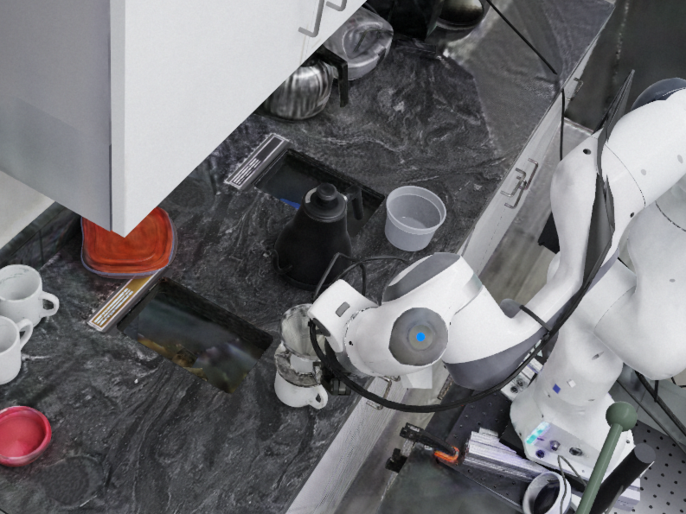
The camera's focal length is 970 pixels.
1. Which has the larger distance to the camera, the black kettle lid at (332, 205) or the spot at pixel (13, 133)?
the black kettle lid at (332, 205)
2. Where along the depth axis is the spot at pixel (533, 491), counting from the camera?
approximately 1.70m
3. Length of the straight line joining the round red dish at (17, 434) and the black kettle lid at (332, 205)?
approximately 0.65m
